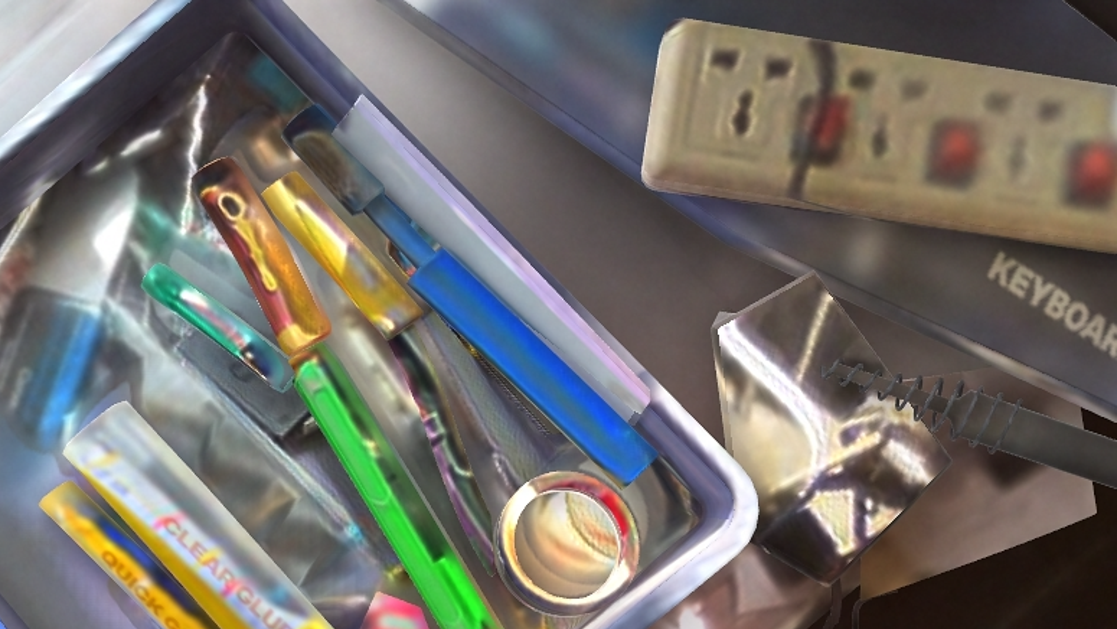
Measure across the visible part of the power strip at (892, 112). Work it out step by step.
Physical size: about 6.3 cm
Opposite edges: (877, 220), (901, 52)
Size in pixels = sqrt((901 - 877)^2 + (220 - 52)^2) = 170 px
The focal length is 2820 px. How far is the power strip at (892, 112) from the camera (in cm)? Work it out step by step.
Distance from the camera = focal length * physical size / size in pixels = 2820 * 6.3 / 170 = 104.5 cm
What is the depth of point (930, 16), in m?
1.080
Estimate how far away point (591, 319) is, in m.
1.038
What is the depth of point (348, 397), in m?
1.073
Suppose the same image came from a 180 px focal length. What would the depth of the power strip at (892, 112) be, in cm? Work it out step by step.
Distance from the camera = focal length * physical size / size in pixels = 180 * 6.3 / 170 = 6.7 cm
